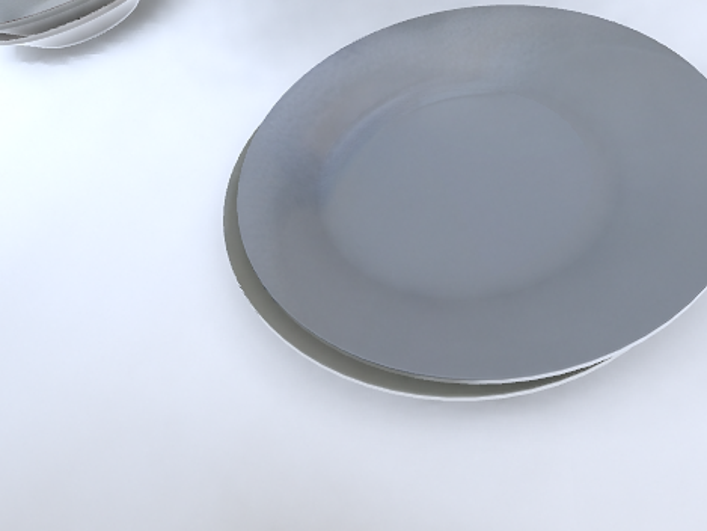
[INFO] measured distance the plate at x=456, y=181 to the spot at pixel x=397, y=42: 0.106 m.
[INFO] the spot at pixel x=133, y=8 vs the plate at x=456, y=181 nearer: The plate at x=456, y=181.
[INFO] the spot at pixel x=593, y=98 distance from viewpoint: 0.199 m.
[INFO] nearest to cam (the spot at pixel x=397, y=42|the spot at pixel x=587, y=260): The spot at pixel x=587, y=260.
[INFO] sensor-to-spot at pixel x=332, y=337 distance: 0.152 m.
[INFO] the spot at pixel x=299, y=171 z distance from camera: 0.217 m.
